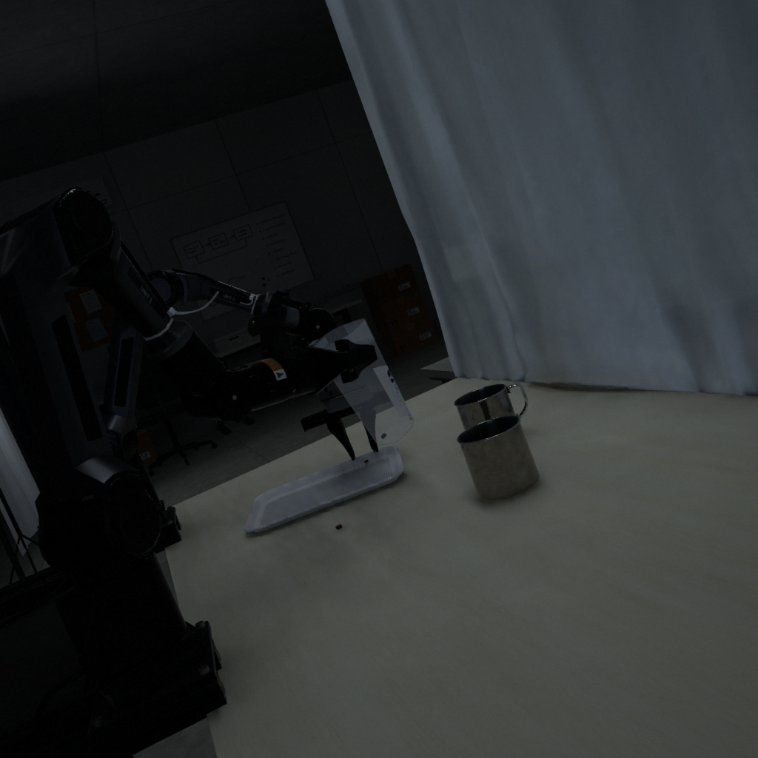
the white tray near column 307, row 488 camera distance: 123.5 cm.
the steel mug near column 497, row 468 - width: 7.8 cm.
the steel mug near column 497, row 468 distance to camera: 86.9 cm.
